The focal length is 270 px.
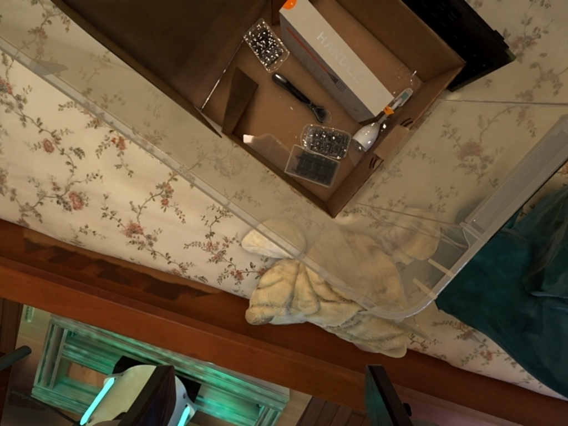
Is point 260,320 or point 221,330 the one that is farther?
point 260,320

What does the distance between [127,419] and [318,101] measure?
0.482 m

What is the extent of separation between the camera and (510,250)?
0.373 metres

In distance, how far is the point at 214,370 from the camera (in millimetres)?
555

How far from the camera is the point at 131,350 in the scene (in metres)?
0.556

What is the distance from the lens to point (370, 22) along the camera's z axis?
1.421 ft

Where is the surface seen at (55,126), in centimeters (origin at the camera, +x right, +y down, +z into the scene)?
(-41.8, -15.9, 50.0)

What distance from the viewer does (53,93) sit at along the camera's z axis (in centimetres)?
48.6

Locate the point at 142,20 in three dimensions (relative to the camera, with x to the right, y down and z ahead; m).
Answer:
(-0.173, -0.235, 0.334)

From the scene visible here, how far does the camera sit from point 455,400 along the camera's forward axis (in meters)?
0.531

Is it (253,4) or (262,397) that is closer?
(253,4)

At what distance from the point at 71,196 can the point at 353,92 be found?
0.544 m

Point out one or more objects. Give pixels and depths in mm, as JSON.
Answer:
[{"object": "long box", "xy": [329, 47], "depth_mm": 358}, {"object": "razor", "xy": [325, 117], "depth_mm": 480}]

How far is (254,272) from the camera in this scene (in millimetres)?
568

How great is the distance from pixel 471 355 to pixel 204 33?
2.670 feet

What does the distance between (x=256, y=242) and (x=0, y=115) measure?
0.544 m

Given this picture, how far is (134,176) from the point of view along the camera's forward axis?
1.698 feet

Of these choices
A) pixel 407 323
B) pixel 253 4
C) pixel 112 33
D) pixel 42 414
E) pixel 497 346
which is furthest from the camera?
pixel 42 414
